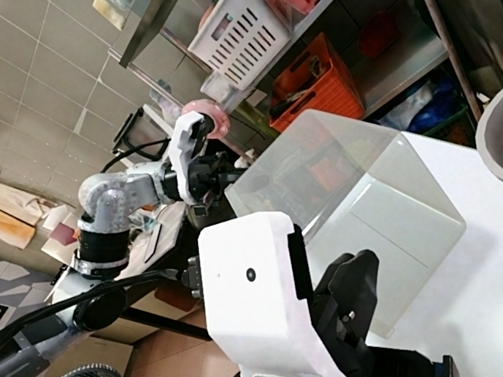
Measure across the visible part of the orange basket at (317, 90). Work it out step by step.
Actual size ≈ 33.5 cm
Edge pixels: (272, 87), (350, 73)
Size in the image = √((350 - 272)² + (87 - 73)²) = 79 px
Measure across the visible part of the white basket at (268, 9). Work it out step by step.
Actual size ≈ 19.6 cm
Edge pixels: (219, 1), (283, 45)
Size in the image = √((283 - 219)² + (45 - 1)²) = 78 px
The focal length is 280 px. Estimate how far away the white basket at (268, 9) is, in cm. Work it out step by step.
Depth = focal length · actual size / size in the image = 280 · 19.6 / 78 = 70.4 cm
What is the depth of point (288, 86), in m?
1.246
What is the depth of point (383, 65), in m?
1.045
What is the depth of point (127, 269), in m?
1.298
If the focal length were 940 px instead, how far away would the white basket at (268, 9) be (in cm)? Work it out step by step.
Depth = focal length · actual size / size in the image = 940 · 19.6 / 78 = 236.2 cm
